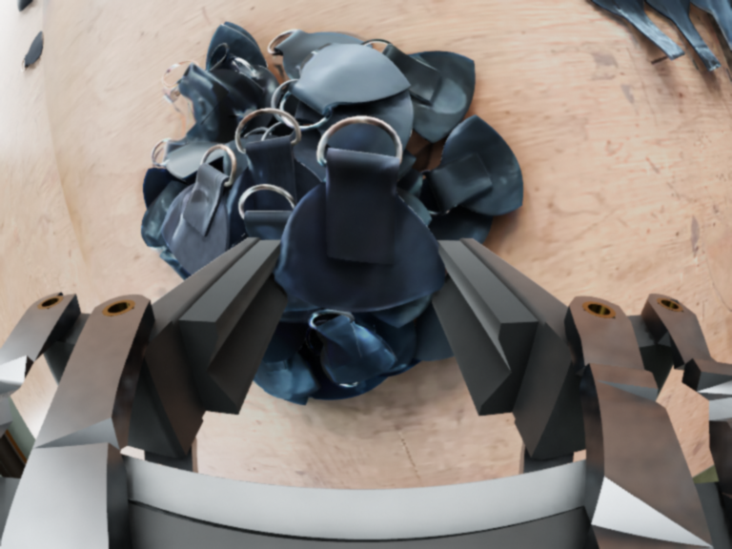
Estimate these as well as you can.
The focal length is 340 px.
the leather blank at (638, 21) horizontal side vs hand	right
forward gap from fingertips along the gripper's axis to the leather blank at (638, 21) (cm)	5.4
Up/down (gripper camera) from the tool axis to the leather blank at (638, 21)	up
